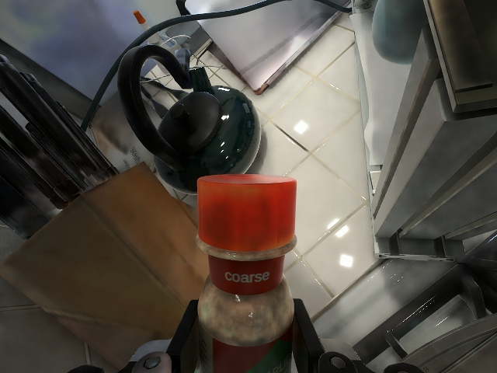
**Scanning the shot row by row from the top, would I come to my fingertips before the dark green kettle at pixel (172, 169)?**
no

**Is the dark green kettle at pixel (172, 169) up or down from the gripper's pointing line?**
up

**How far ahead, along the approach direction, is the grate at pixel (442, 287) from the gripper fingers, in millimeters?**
120 millimeters

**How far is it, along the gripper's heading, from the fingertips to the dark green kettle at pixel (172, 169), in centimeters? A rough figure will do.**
22 centimeters

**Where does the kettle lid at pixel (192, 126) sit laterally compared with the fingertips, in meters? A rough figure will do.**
0.08 meters left

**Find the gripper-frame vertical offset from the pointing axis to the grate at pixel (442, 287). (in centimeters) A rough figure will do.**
5 centimeters down

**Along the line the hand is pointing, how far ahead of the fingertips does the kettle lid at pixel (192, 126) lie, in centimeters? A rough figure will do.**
22 centimeters

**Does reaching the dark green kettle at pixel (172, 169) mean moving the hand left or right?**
left

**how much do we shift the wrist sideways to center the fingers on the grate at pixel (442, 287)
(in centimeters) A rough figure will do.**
21 centimeters right

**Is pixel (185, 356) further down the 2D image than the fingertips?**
yes

